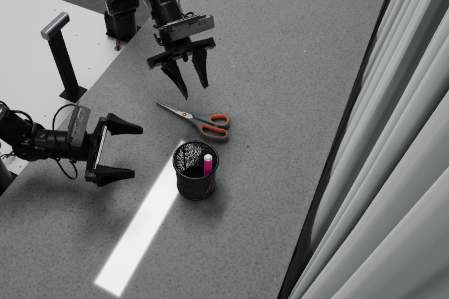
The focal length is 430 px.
- What's the distance to the black mesh bin from the camera position?
- 32.9 inches.
- How much length does the black mesh bin have?
- 5.1 inches.
- Quick check: width of the black mesh bin?
- 3.1 inches.
